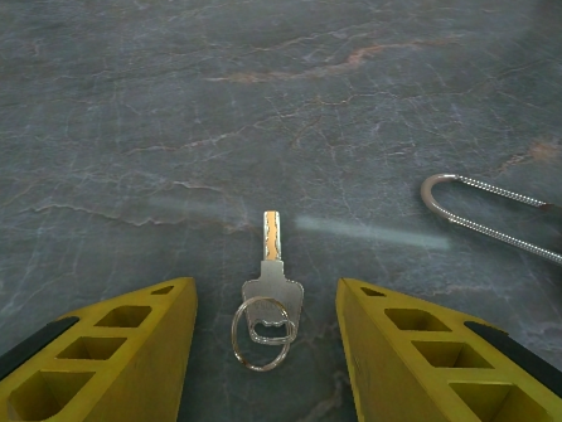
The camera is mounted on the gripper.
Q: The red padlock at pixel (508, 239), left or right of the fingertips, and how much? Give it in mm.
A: Right 90 millimetres.
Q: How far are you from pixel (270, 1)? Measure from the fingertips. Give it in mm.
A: 228 millimetres.
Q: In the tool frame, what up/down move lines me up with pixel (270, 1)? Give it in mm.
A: Up 114 millimetres.
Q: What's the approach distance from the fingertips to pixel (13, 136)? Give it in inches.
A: 2.8 inches.
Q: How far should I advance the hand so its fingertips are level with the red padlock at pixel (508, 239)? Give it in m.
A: 0.017 metres.
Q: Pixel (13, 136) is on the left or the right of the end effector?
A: Left.
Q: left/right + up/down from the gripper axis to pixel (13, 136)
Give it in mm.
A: Left 141 millimetres, up 33 millimetres.
